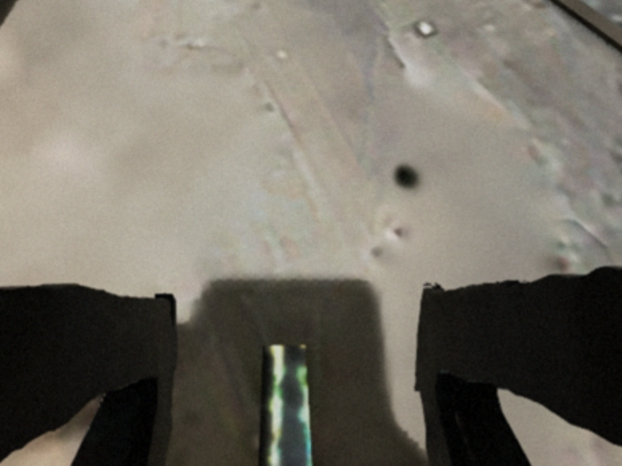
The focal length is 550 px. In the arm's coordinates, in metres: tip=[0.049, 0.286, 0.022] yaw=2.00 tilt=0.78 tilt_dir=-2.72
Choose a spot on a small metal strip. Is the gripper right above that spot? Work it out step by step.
Small metal strip: pixel (287, 391)
Spot straight below the gripper: (290, 401)
Gap right in the image ≈ 0.000 m
Gap up in the image ≈ 0.002 m
Image right, in the arm's axes = (cos(yaw), sin(yaw)) = (cos(2.00), sin(2.00)) = (-0.416, 0.909)
Image up, in the arm's axes = (-sin(yaw), cos(yaw)) = (-0.909, -0.416)
Move = gap right · image right + gap up · image up = 0.000 · (-0.416, 0.909) + 0.002 · (-0.909, -0.416) = (-0.002, -0.001) m
Goal = tip + move = (0.049, 0.286) + (-0.002, -0.001) = (0.047, 0.285) m
Distance to move = √((-0.002)² + (-0.001)²) = 0.002 m
Lined up (within 0.02 m)? 0.002 < 0.02, so yes
